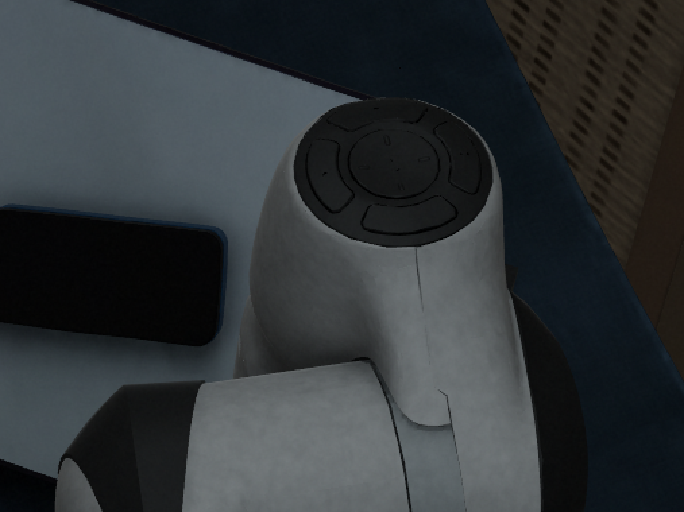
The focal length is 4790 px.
range to the spot at (487,495) = 163 cm
depth reading for the spot at (476,187) = 165 cm
d_depth(the spot at (659,438), the spot at (123,412)) = 69 cm
the spot at (487,495) → the spot at (553,90) length = 139 cm
farther from lens, the spot at (422,148) or the spot at (553,90) = the spot at (553,90)
